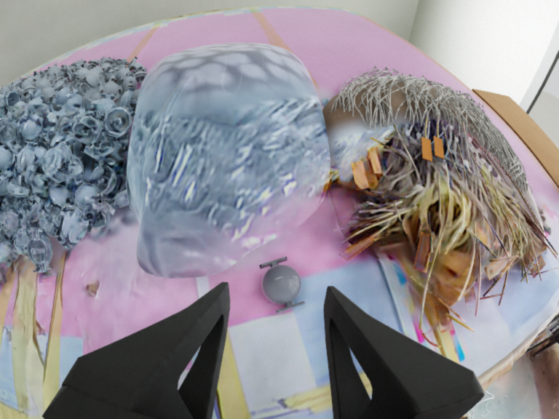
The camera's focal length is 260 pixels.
- farther-by the orange-brown rectangular tag @ (425, 143) vs the translucent plastic bag @ (234, 108): 0.036 m
- the surface at (107, 213) z-depth: 0.162 m
- closer: the surface at (407, 237) or the surface at (140, 246): the surface at (140, 246)
- less depth (the surface at (262, 59) vs the surface at (454, 252)): the surface at (454, 252)
